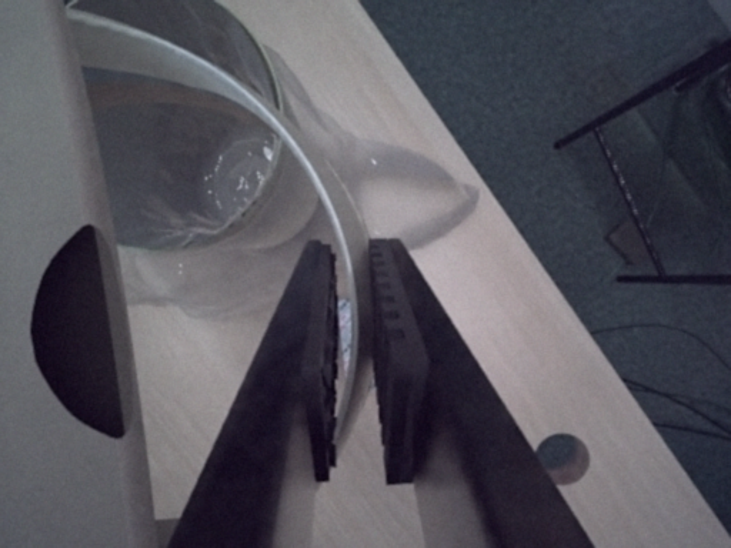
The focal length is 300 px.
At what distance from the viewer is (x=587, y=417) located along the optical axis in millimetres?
279

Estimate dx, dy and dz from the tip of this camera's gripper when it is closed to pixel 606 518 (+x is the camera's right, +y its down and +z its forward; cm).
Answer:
(22.7, 22.6, 21.1)

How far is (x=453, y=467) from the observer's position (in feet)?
0.086

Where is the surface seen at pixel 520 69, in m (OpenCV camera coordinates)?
(0.446, -0.590, 0.872)

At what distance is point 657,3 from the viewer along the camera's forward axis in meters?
0.848

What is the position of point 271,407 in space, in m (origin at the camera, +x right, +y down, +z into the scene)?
(-0.009, 0.012, 0.028)

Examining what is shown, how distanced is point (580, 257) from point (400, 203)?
2.815ft

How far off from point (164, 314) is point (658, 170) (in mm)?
1232

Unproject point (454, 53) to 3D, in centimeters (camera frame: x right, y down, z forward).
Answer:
(25.9, -63.9, 87.8)

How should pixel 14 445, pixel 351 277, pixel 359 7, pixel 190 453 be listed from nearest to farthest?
1. pixel 14 445
2. pixel 351 277
3. pixel 359 7
4. pixel 190 453

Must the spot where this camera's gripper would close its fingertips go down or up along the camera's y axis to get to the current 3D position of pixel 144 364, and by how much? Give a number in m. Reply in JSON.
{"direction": "down", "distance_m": 0.086}

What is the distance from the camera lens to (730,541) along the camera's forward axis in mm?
279

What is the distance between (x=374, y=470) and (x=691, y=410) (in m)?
1.136

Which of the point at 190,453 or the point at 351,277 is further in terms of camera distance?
the point at 190,453

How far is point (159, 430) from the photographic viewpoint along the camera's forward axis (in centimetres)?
29.8

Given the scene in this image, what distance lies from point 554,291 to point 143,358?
0.394 m

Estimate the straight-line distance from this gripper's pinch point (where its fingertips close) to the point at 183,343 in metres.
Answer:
0.287

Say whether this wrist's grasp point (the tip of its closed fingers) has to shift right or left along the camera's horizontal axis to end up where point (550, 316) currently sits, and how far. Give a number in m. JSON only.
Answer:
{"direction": "right", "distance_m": 0.171}

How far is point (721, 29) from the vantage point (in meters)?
0.844

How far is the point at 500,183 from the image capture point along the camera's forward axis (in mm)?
890

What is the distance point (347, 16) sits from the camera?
0.271 meters

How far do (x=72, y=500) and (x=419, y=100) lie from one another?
0.314 meters

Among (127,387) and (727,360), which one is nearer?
(127,387)

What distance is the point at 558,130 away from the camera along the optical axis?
87.6cm

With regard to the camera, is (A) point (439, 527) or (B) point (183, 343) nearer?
(A) point (439, 527)

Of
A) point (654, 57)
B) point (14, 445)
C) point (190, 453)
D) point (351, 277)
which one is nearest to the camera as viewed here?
point (14, 445)

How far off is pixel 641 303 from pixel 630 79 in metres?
0.643
